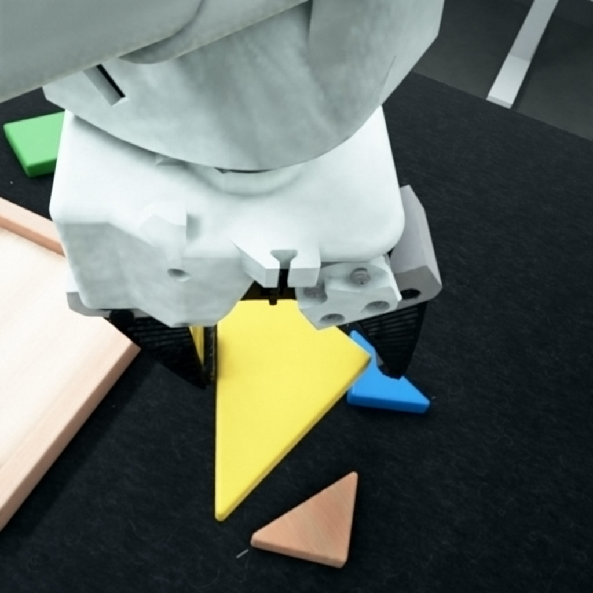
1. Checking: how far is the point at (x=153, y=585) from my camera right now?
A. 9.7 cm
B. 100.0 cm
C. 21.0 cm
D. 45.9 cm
C. 21.0 cm
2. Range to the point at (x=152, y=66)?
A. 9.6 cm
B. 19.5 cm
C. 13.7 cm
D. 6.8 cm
A. 9.6 cm
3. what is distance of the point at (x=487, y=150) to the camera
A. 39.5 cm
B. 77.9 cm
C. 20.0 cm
A. 39.5 cm
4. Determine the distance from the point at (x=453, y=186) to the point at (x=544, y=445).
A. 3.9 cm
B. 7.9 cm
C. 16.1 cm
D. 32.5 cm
C. 16.1 cm
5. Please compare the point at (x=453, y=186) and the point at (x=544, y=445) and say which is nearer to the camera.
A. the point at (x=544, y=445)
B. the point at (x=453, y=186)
A. the point at (x=544, y=445)
